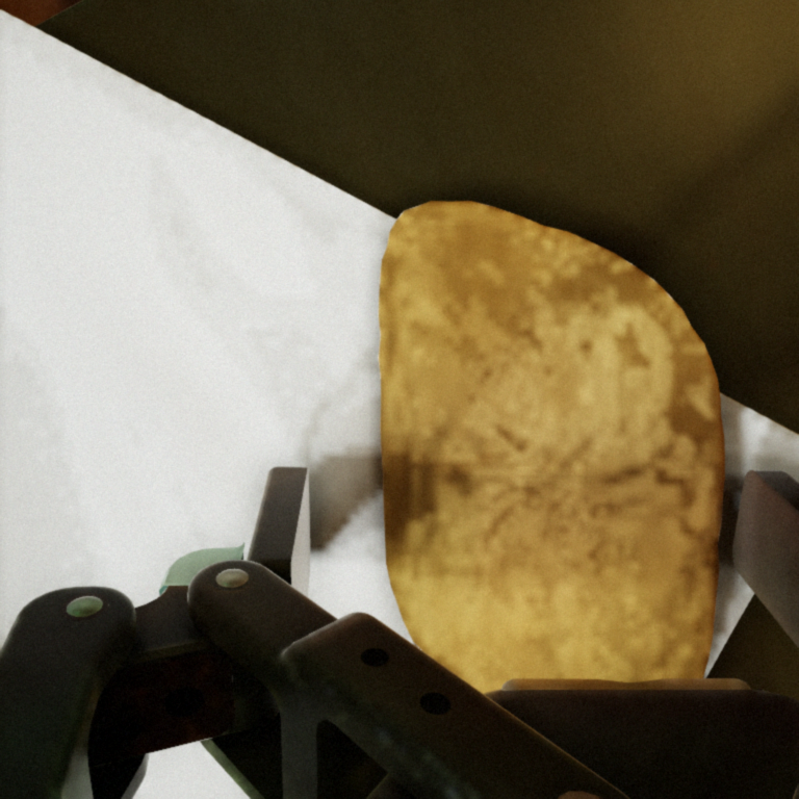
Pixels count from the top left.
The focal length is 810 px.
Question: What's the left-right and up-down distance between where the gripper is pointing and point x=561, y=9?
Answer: Right 0.006 meters, then up 0.092 meters

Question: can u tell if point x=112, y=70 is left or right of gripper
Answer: Left

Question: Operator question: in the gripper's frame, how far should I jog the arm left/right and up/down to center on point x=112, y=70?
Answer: Left 0.076 meters, then up 0.081 meters

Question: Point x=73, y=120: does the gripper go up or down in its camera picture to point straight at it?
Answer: Up

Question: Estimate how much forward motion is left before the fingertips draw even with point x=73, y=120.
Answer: 0.005 meters

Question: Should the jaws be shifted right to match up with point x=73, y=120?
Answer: Nope

